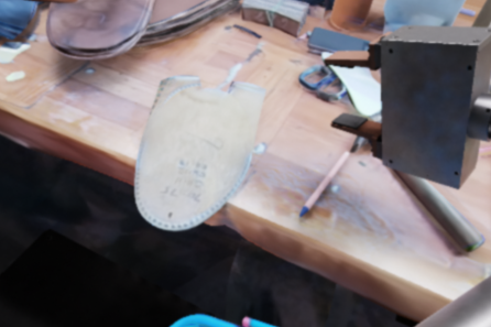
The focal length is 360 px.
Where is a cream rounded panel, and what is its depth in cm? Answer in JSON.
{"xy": [219, 138], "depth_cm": 51.6}
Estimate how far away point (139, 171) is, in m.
0.463
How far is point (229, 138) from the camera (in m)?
0.518
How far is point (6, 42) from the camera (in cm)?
61.8
